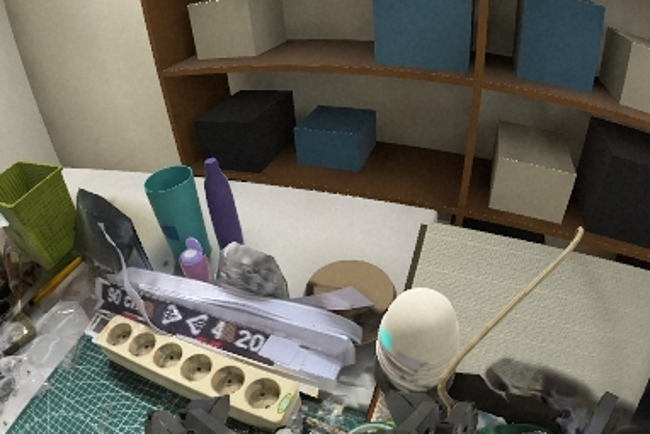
<question>What distance along the pointing axis separates the jaws from the printed strips located at (310, 359)? A rough figure will do.</question>
<answer>Still 23 centimetres.</answer>
<question>How far apart sideways are the gripper tips and the cream power strip located at (164, 365), and in what direction? A rough figure will do.</question>
<answer>Just about 17 centimetres to the left.</answer>
<question>Work out how far the gripper fingertips are from the transparent snap straps located at (303, 407). A rough figure will do.</question>
<answer>About 20 centimetres.</answer>
<question>Does the direction the gripper faces take it within 3.4 centimetres of point (307, 387)? (yes/no)</question>
<answer>No</answer>
<question>How far into the scene is the cream power strip located at (164, 365), counting from the camera? A rough figure will do.</question>
<answer>48 centimetres or so.</answer>
